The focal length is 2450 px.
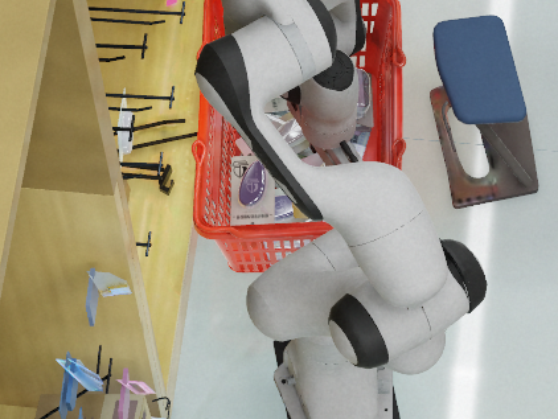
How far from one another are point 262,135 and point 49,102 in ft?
0.894

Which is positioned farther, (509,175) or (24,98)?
(509,175)

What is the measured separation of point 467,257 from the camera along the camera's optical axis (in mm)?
3171

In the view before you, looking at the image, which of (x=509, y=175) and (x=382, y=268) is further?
(x=509, y=175)

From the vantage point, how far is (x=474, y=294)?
3.176 meters

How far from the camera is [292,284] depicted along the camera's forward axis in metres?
3.433

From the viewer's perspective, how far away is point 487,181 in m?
4.065

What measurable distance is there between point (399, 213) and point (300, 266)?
1.411 feet

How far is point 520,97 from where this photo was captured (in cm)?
392.0

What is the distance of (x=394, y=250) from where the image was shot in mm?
3050

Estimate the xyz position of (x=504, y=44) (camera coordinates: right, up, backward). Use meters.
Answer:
(0.366, 0.268, -3.969)

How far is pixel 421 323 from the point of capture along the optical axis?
315.2 centimetres

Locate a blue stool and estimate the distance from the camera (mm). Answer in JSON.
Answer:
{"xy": [474, 70], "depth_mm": 3948}

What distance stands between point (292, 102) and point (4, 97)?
1376 mm

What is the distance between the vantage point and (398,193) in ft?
10.005

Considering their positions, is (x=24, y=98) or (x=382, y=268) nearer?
(x=24, y=98)

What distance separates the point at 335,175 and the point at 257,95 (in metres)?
0.142

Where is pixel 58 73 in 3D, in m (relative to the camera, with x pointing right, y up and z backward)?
(-0.257, 0.159, -2.857)
